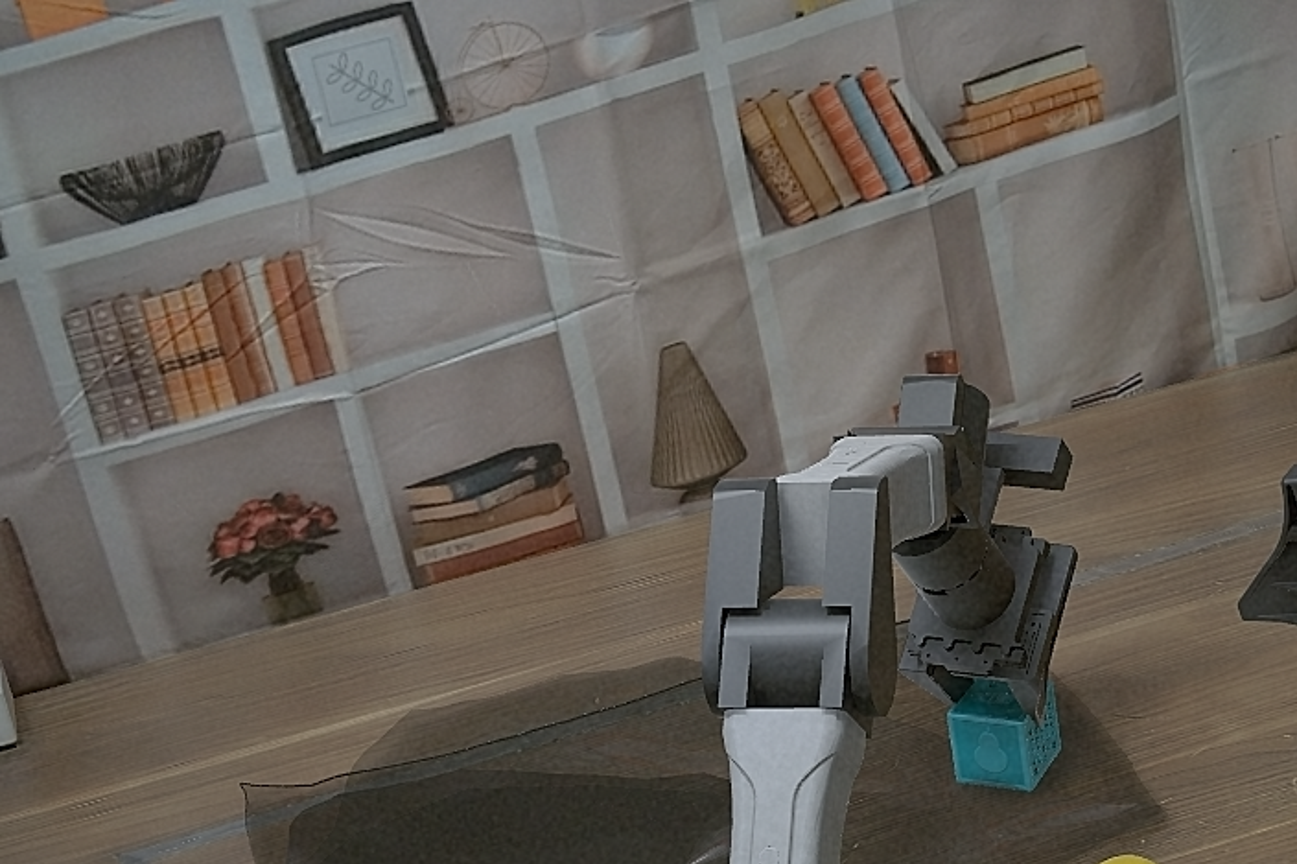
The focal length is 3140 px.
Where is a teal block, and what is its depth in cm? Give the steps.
Position in the image: (993, 750)
Edges: (949, 732), (1059, 735)
Apparent size = sqrt((1059 - 949)**2 + (735 - 732)**2) = 110 px
True size ~ 7.6 cm
Distance from the camera = focal length * true size / apparent size = 3140 * 7.6 / 110 = 216.9 cm
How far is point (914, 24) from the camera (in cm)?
238.0
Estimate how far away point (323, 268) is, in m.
2.27
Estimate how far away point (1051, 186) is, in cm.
247.4
